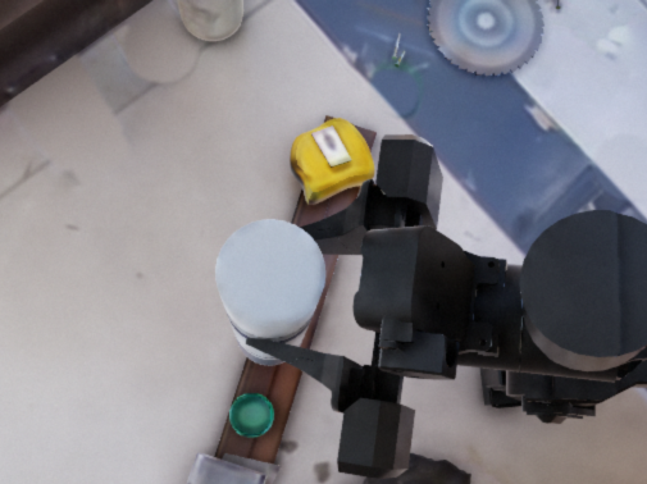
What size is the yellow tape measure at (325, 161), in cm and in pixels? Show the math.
True size ≈ 7.2 cm
Opposite edges: (294, 177), (366, 142)
Apparent size = √((366 - 294)² + (177 - 142)²) = 80 px
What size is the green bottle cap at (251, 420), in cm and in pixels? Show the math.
True size ≈ 3.8 cm
Opposite edges: (251, 393), (251, 437)
Apparent size = 437 - 393 = 44 px
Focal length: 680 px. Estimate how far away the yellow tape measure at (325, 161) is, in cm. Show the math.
Distance from the camera = focal length × true size / apparent size = 680 × 7.2 / 80 = 61.2 cm
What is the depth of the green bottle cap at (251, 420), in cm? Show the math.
Distance from the camera = focal length × true size / apparent size = 680 × 3.8 / 44 = 58.7 cm
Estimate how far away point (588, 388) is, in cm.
46.7
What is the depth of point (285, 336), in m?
0.396
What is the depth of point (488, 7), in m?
0.690
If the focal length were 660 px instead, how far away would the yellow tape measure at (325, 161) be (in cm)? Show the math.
Distance from the camera = focal length × true size / apparent size = 660 × 7.2 / 80 = 59.4 cm
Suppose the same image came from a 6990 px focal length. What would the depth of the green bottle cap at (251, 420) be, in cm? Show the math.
Distance from the camera = focal length × true size / apparent size = 6990 × 3.8 / 44 = 603.7 cm
